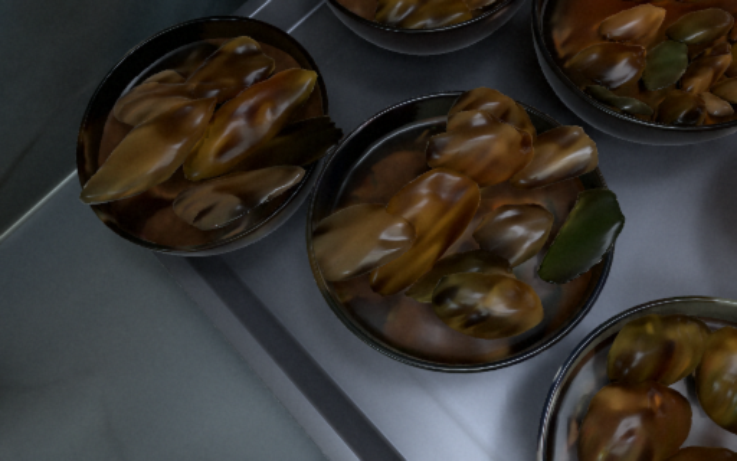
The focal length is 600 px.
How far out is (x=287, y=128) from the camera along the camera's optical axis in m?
0.244

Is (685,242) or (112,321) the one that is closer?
(685,242)

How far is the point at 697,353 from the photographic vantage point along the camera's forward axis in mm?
186

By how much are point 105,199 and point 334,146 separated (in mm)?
90

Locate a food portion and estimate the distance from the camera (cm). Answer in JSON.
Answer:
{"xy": [433, 247], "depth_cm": 21.4}

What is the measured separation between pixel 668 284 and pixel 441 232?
106mm

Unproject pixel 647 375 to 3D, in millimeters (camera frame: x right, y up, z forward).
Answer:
(86, -45, 185)

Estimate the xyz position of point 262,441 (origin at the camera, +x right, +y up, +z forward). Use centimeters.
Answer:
(-4.4, -8.9, 25.2)

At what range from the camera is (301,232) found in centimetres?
27.9

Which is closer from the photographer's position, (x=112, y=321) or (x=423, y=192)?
(x=423, y=192)

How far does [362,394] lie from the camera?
250mm

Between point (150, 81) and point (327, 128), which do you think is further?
point (150, 81)

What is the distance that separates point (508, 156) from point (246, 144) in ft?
0.341

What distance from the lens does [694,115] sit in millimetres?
214

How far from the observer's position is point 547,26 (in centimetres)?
24.9

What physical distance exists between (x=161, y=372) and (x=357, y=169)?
0.420 ft

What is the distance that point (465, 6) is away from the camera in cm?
25.3

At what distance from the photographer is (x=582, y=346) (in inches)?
7.62
